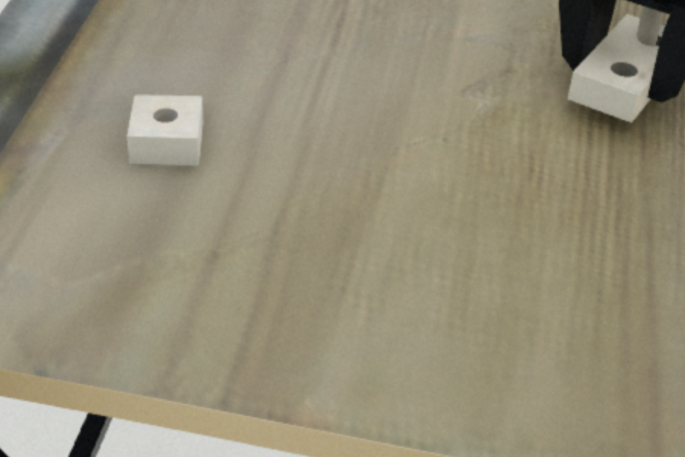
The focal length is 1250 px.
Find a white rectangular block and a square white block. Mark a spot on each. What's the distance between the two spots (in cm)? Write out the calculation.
White rectangular block: at (612, 63), depth ≈ 53.9 cm
Square white block: at (161, 123), depth ≈ 51.6 cm
Difference in the image plane ≈ 19.5 cm
Depth difference = 53.9 - 51.6 = 2.3 cm
Total distance = √(difference in the image plane² + depth difference²) = √(19.5² + 2.3²) = 19.6 cm
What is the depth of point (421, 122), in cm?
54.5
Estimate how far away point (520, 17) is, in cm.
61.3
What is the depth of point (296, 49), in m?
0.589
